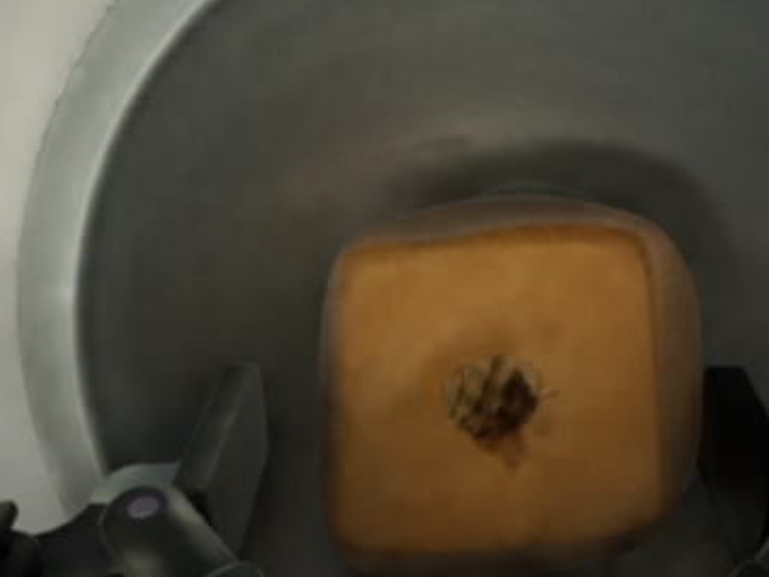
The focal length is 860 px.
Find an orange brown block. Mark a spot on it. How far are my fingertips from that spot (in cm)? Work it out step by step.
Where the fingertips would meet: pixel (484, 373), depth ~ 17.7 cm
Orange brown block: pixel (584, 335), depth ~ 14.2 cm
Ahead = object depth - fingertip depth = 14.2 - 17.7 = -3.5 cm
Right of the fingertips ~ 1.5 cm
Down from the fingertips ~ -0.8 cm
Total distance = sqrt(ahead**2 + right**2 + down**2) = sqrt((-3.5)**2 + 1.5**2 + (-0.8)**2) = 3.9 cm
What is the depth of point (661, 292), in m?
0.14
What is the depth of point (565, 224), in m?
0.14
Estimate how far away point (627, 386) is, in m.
0.14
